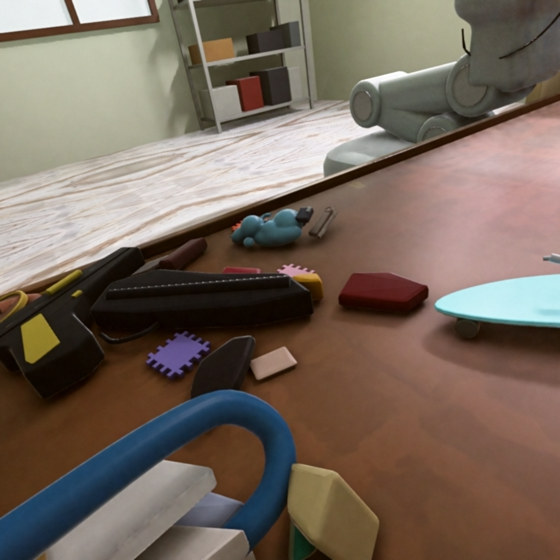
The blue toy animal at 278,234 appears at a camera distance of 0.43 m.
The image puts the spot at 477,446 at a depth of 0.20 m.
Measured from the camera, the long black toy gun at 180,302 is 0.32 m away.
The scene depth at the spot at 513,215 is 0.42 m.
